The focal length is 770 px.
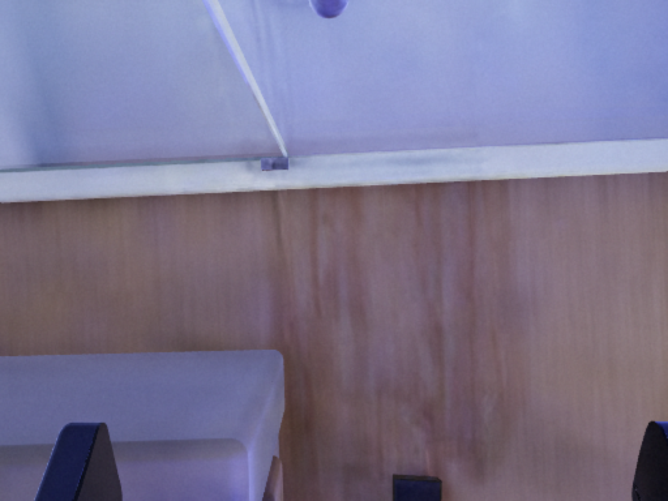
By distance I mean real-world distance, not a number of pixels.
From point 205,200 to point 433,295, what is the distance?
17.25 inches

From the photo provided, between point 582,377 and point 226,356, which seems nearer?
point 226,356

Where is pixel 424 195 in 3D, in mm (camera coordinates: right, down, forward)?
(161, -98, 1367)

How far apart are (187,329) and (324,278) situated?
25.9 centimetres

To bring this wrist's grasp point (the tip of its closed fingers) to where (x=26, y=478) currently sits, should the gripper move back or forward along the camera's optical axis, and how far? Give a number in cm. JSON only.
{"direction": "forward", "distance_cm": 51.4}

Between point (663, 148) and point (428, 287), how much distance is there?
470 millimetres

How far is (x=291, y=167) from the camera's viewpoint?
1.33 metres

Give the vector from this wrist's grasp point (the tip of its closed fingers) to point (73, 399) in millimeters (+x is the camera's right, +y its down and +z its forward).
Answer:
(-296, 138, 719)

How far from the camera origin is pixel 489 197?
4.482 feet

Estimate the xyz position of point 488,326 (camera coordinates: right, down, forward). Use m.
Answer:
(0.273, 0.135, 1.364)

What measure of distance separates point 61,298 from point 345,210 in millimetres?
525

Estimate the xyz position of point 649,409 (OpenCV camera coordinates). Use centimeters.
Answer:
(55.5, 27.9, 136.0)

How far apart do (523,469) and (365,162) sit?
0.61 meters

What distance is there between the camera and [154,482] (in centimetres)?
65.5

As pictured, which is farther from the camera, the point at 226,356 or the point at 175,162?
the point at 175,162

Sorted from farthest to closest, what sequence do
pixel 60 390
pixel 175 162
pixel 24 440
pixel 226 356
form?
pixel 175 162
pixel 226 356
pixel 60 390
pixel 24 440

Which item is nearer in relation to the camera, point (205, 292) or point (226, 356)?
point (226, 356)

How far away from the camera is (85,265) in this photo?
4.491 feet

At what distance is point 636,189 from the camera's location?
136.5 centimetres

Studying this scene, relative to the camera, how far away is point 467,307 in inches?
53.71

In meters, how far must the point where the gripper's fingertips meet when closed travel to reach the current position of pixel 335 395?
1.25

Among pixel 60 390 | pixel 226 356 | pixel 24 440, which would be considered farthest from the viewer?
pixel 226 356

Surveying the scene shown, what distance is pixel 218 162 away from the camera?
132.7 cm

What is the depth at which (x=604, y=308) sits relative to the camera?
1.36 m

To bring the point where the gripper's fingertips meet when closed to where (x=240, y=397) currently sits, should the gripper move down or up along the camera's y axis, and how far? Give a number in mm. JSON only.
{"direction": "down", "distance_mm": 134}

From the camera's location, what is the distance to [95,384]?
3.120ft

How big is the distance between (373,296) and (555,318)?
0.32 meters
